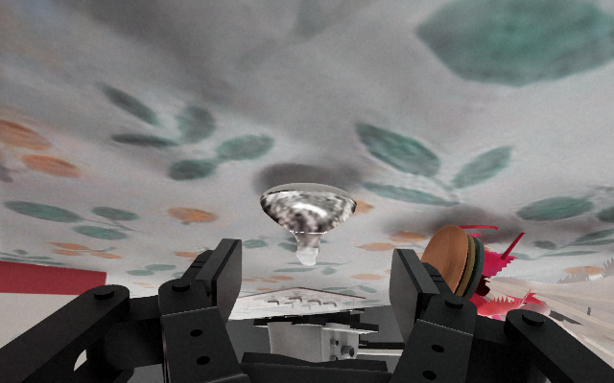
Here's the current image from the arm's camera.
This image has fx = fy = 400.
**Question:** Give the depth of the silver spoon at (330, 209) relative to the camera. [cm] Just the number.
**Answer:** 18.0

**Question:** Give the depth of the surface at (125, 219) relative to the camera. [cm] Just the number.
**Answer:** 22.1

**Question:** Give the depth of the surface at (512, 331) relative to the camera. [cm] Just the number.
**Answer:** 10.0

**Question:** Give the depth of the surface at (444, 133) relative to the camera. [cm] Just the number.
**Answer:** 12.4

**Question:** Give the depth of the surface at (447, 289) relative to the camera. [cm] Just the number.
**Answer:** 12.7

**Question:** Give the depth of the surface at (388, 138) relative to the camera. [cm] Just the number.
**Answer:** 12.8

